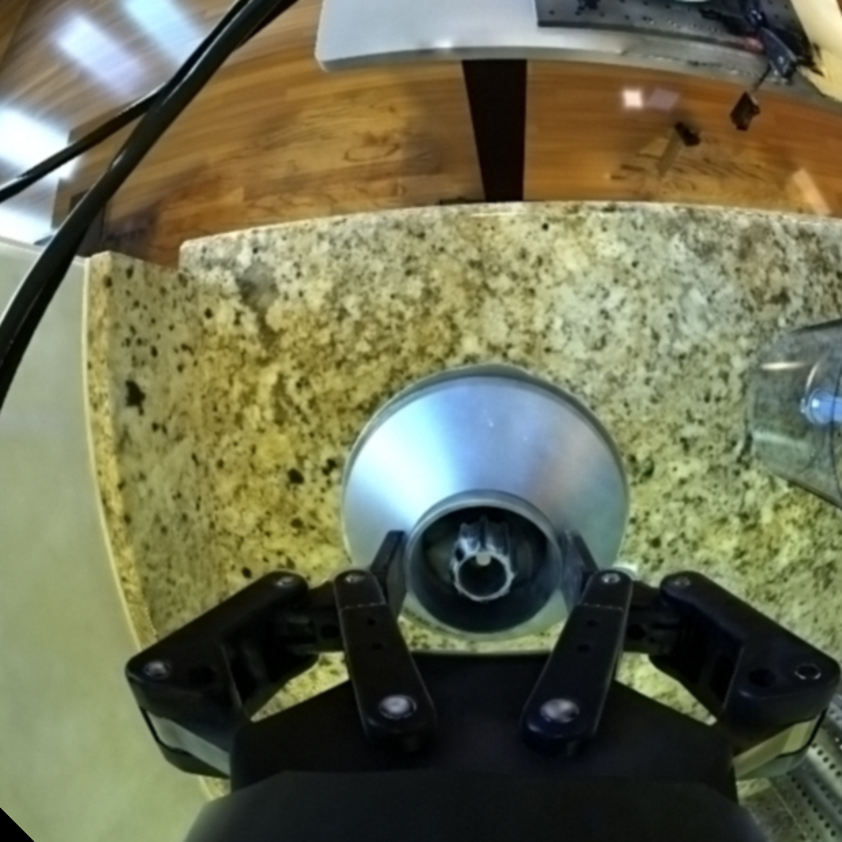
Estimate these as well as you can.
<question>Is the clear container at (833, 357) left or right of the robot hand?</question>
<answer>right</answer>
<question>With 0.8 in more along my pointing direction, would I still be short of the clear container? (yes/no)</question>
<answer>yes</answer>
